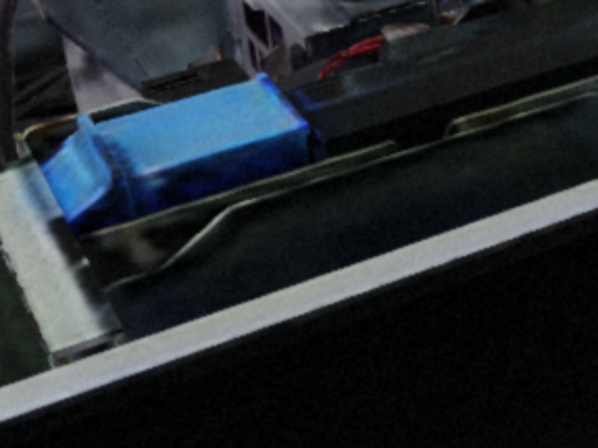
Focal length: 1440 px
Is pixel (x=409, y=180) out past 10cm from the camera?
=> Yes
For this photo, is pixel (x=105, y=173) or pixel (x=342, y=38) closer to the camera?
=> Looks like pixel (x=105, y=173).
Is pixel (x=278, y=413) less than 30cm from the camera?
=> Yes
